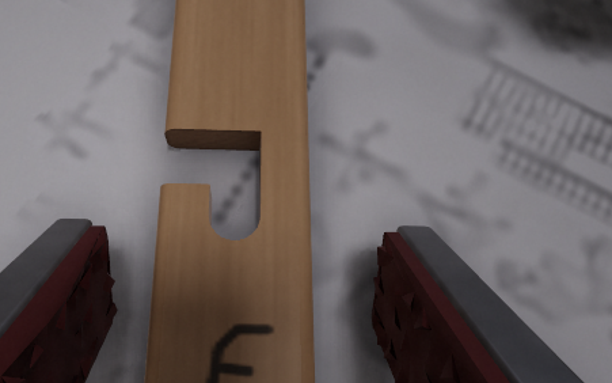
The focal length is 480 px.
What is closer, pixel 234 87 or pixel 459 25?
pixel 234 87

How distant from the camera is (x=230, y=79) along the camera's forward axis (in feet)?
0.31

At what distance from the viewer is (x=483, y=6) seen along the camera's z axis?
0.396ft

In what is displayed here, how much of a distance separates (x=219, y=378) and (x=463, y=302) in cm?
4.0

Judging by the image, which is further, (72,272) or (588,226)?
(588,226)

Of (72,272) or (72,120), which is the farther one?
(72,120)

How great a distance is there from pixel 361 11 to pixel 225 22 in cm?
3.4

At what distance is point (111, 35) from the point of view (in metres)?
0.10

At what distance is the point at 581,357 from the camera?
0.09 m

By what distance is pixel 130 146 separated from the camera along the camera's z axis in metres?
0.10

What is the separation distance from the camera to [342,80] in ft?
0.35

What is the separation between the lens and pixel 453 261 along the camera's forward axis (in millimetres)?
64

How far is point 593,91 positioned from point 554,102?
10mm

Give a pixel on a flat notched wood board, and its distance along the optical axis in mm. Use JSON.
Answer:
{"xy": [257, 334], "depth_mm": 77}

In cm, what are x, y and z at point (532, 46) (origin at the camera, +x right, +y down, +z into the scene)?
(5.1, -3.3, 11.8)

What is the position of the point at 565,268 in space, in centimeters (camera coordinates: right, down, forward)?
(5.0, 1.5, 9.9)

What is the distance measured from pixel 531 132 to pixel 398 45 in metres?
0.03

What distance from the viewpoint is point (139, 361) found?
0.08 meters
